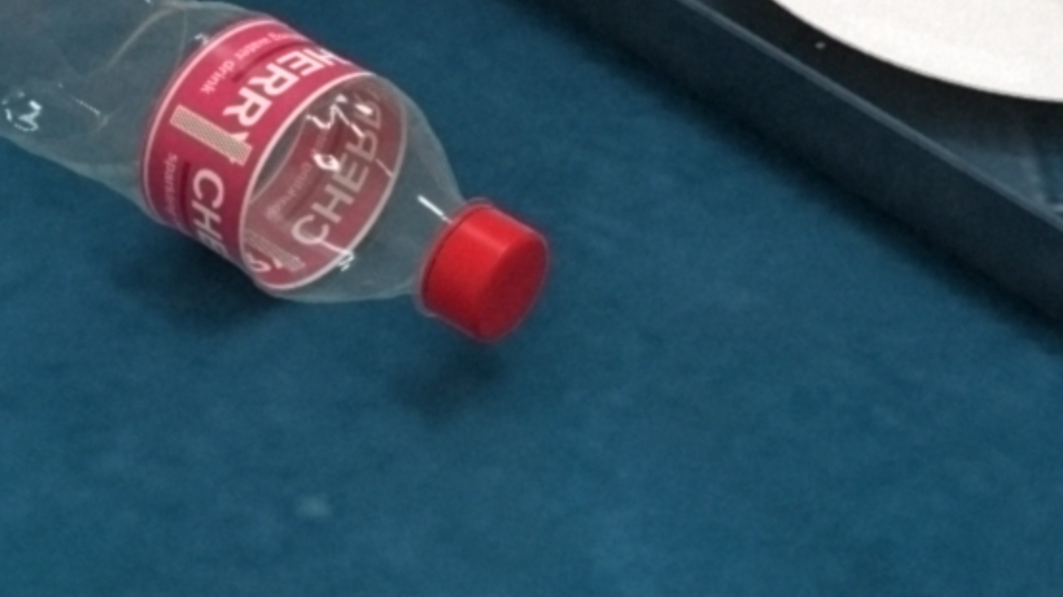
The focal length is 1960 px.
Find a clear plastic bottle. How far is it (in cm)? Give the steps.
Location: (284, 118)
Endpoints: (157, 220), (270, 16)
Size in the image = √((270 - 157)² + (220 - 16)²) = 233 px
Physical size ≈ 5.9 cm
Distance from the camera = focal length × physical size / size in the image = 1960 × 5.9 / 233 = 49.6 cm
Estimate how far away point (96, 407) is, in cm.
46.6
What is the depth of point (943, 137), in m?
0.586
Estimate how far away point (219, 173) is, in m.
0.476
